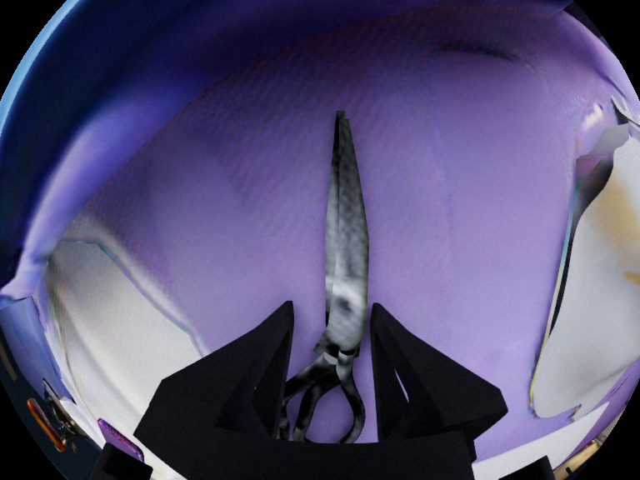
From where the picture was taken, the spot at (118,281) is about 0.122m away.
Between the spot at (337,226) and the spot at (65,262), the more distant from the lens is the spot at (65,262).
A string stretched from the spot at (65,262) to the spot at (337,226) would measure 0.238m.
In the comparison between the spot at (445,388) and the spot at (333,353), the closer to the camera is the spot at (445,388).
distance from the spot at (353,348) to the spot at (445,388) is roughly 0.075m
